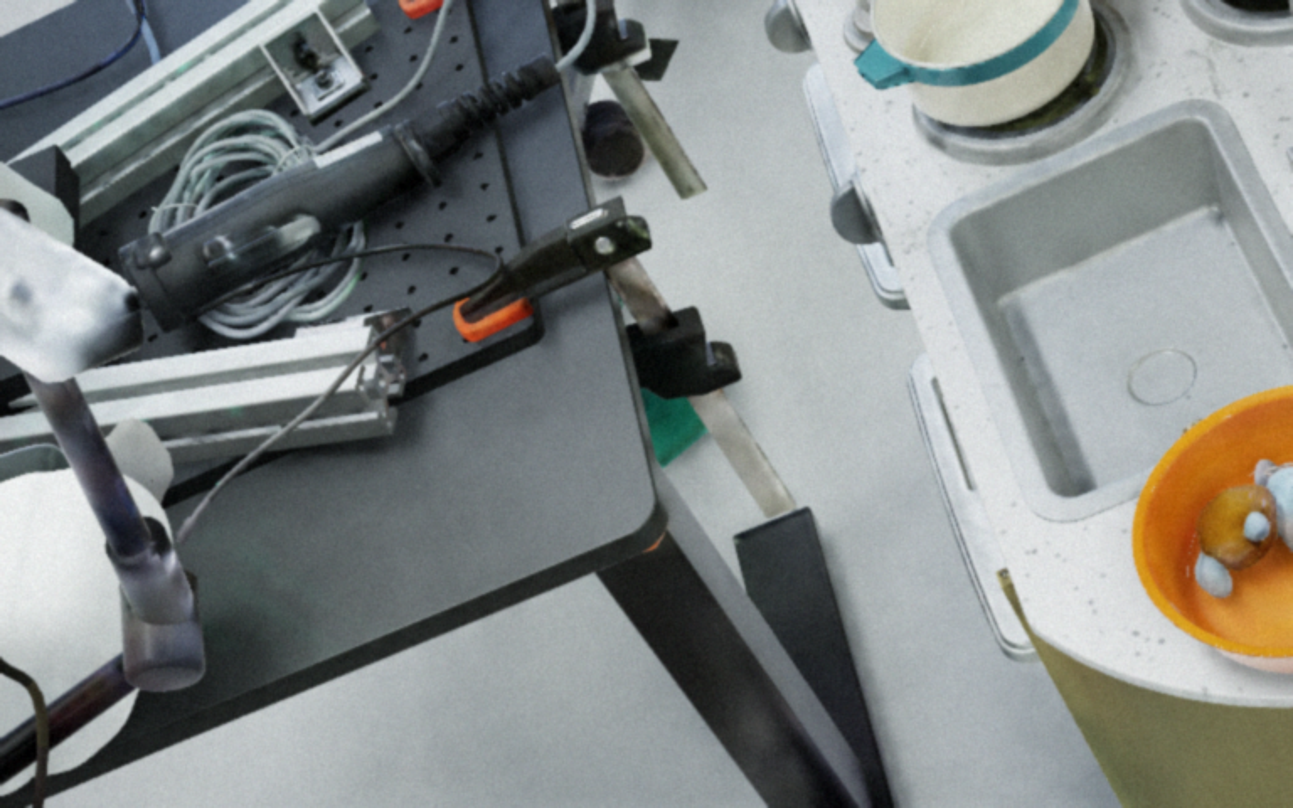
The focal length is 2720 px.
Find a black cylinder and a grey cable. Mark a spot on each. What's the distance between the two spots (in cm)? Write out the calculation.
Black cylinder: pixel (263, 234), depth ≈ 141.9 cm
Grey cable: pixel (207, 148), depth ≈ 150.0 cm
Difference across the image ≈ 6.7 cm
Depth difference = 150.0 - 141.9 = 8.1 cm
Total distance = √(difference across the image² + depth difference²) = √(6.7² + 8.1²) = 10.5 cm
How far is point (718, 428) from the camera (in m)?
1.457
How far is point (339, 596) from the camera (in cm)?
131.7
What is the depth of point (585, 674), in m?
2.233
